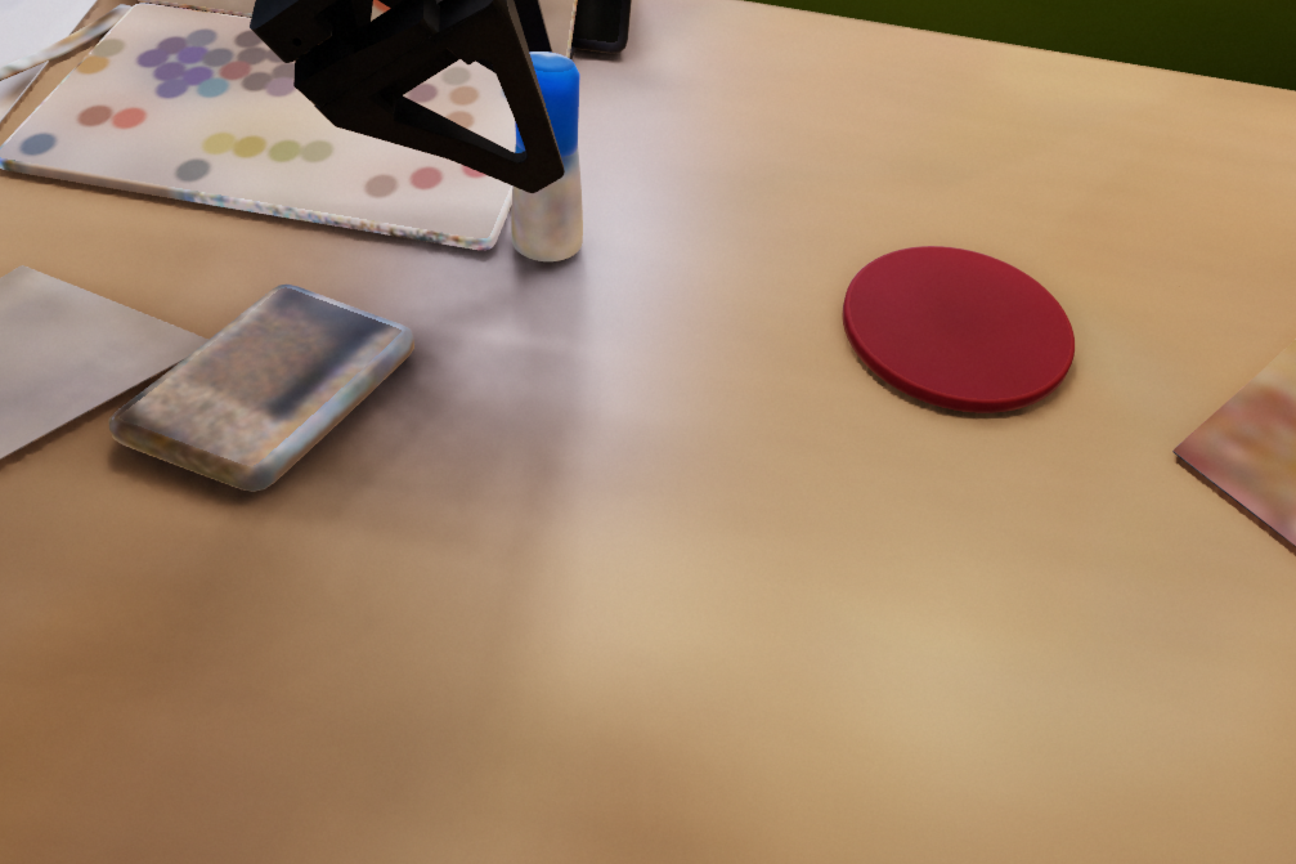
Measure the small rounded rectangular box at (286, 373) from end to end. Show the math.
True size ≈ 8.5 cm
Edge pixels: (173, 463), (367, 311)
Size in the image = √((367 - 173)² + (463 - 311)²) = 246 px
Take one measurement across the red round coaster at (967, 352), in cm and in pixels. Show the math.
True size ≈ 8.8 cm
Edge pixels: (847, 292), (1070, 366)
Size in the image = √((1070 - 847)² + (366 - 292)²) = 235 px
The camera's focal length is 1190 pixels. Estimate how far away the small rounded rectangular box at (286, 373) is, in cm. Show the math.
Distance from the camera = focal length × true size / size in the image = 1190 × 8.5 / 246 = 41.1 cm
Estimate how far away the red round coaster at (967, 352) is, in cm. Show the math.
Distance from the camera = focal length × true size / size in the image = 1190 × 8.8 / 235 = 44.6 cm
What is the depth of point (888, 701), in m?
0.35
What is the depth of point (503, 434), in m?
0.40
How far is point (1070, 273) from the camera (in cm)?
49.1
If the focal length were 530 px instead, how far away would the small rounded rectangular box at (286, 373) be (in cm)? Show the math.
Distance from the camera = focal length × true size / size in the image = 530 × 8.5 / 246 = 18.3 cm
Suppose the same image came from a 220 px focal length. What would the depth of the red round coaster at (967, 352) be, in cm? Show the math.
Distance from the camera = focal length × true size / size in the image = 220 × 8.8 / 235 = 8.2 cm
